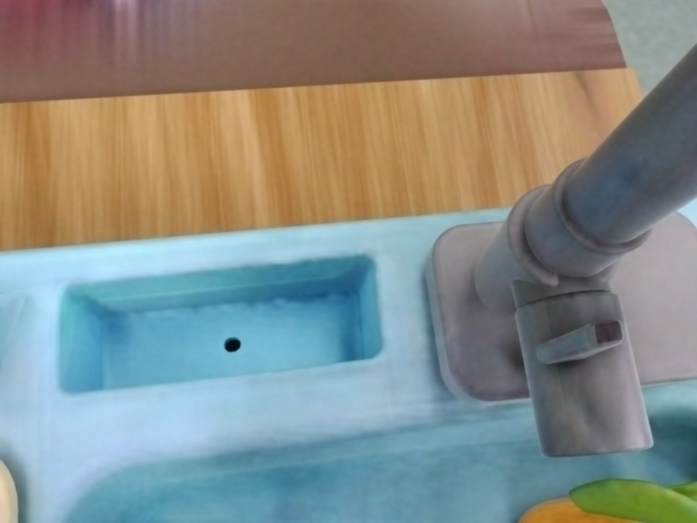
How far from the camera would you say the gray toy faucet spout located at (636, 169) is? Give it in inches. Roughly 4 in.
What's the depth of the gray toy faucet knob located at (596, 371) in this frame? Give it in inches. Roughly 5 in.
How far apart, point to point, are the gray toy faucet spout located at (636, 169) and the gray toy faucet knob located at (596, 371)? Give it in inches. Roughly 2 in.
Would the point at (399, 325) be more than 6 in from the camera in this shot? Yes.
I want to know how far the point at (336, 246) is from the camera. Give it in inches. Roughly 8 in.
